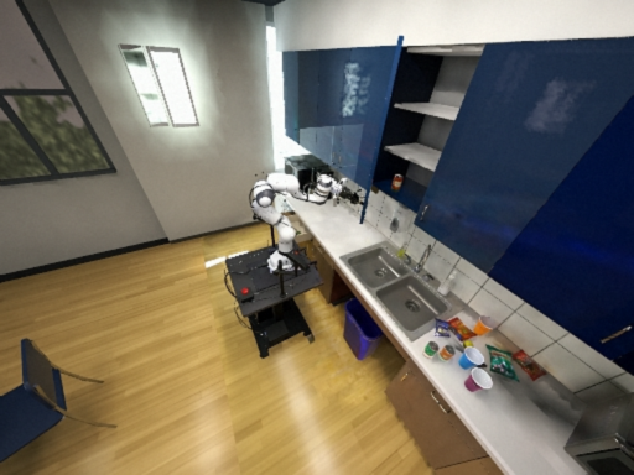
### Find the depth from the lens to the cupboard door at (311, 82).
Approximately 1.93m.

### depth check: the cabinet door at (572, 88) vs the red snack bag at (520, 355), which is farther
The red snack bag sits farther back.

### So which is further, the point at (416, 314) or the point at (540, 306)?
That would be the point at (416, 314).

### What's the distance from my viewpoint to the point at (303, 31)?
About 1.86m from the camera.

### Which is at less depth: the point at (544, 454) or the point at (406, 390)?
Going with the point at (544, 454).

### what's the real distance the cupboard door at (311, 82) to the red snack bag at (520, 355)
Just about 2.53m.

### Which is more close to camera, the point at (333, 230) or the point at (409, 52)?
The point at (409, 52).

